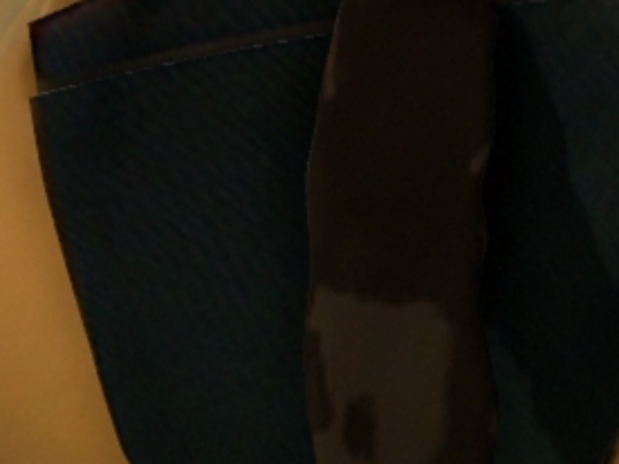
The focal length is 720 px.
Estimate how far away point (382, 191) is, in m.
0.10
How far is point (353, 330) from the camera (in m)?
0.09
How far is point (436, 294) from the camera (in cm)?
9.3
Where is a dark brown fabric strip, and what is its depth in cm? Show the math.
Position in the image: (420, 95)
Edge pixels: (303, 359), (491, 358)
Size in the image = sqrt((491 - 303)^2 + (359 - 358)^2) = 188 px
Real size ≈ 2.4 cm
Depth = focal length * real size / size in the image = 720 * 2.4 / 188 = 9.2 cm
